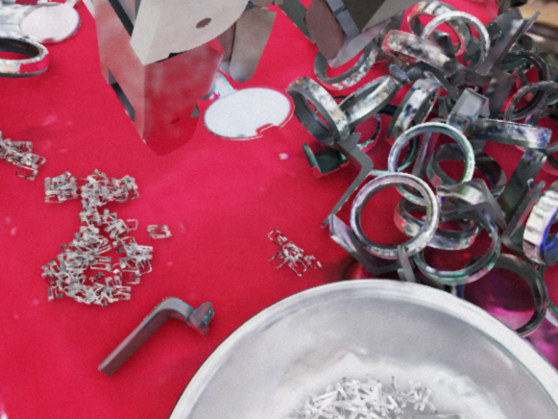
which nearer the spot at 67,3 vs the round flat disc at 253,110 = round flat disc at 253,110
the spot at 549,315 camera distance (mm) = 370
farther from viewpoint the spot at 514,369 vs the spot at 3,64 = spot at 3,64
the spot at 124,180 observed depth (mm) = 437
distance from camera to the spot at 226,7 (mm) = 139
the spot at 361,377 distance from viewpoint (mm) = 355
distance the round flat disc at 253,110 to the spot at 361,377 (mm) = 204
